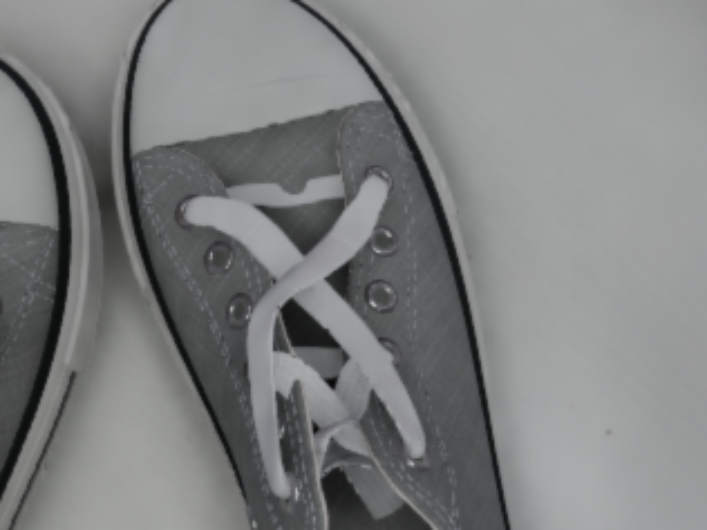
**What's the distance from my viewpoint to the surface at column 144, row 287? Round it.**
27 centimetres

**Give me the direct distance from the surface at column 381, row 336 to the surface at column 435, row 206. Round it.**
5 centimetres

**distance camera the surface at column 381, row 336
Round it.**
24 centimetres

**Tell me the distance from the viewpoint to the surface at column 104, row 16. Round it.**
32 centimetres

